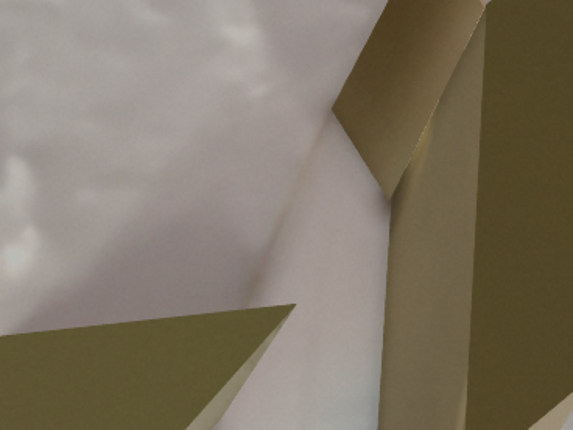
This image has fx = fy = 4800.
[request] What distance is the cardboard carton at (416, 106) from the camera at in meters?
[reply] 2.49 m
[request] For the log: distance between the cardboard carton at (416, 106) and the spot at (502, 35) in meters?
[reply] 0.12 m
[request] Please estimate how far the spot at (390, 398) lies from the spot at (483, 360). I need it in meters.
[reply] 0.19 m
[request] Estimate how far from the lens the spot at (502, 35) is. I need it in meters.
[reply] 2.37 m
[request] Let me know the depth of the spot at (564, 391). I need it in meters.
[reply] 2.30 m
